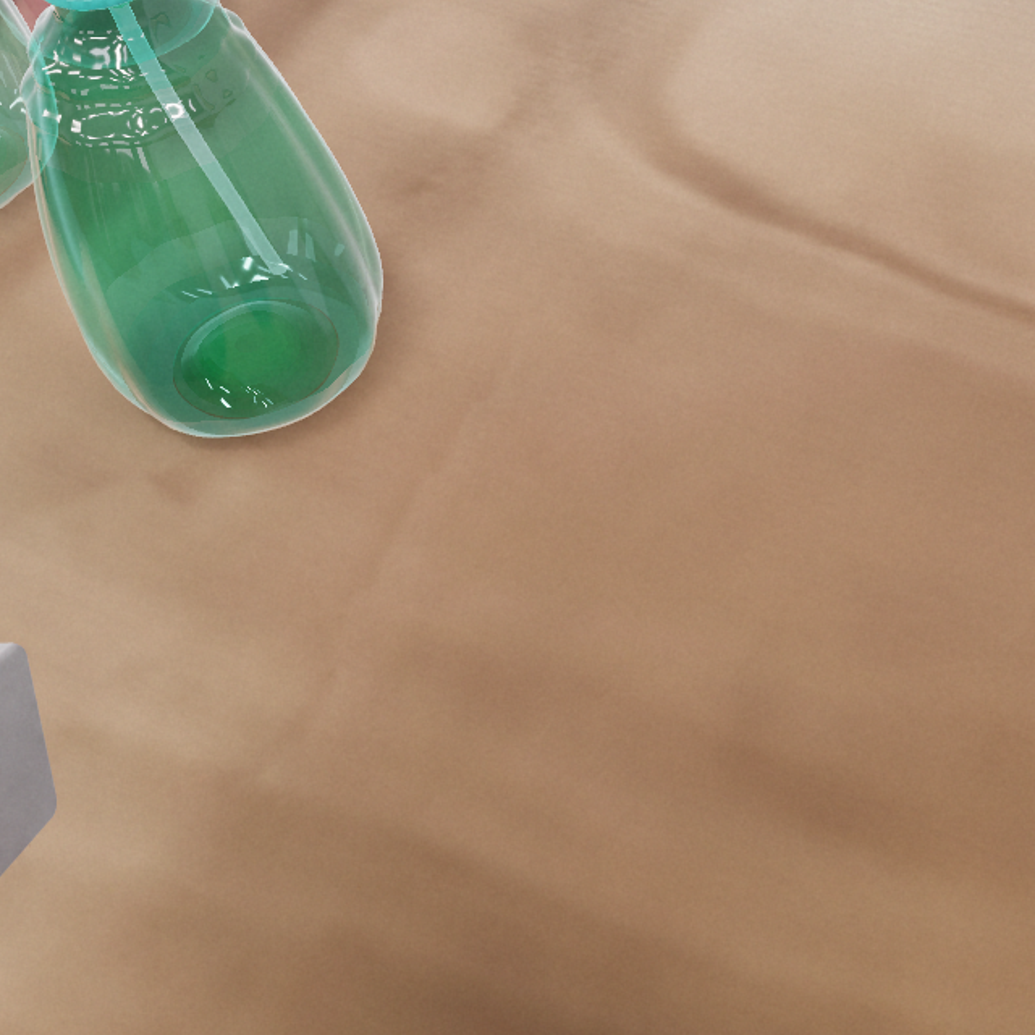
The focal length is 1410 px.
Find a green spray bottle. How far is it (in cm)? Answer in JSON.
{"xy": [136, 164], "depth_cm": 33.8}
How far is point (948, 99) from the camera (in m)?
0.488
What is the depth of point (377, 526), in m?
0.398
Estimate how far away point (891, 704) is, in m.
0.359
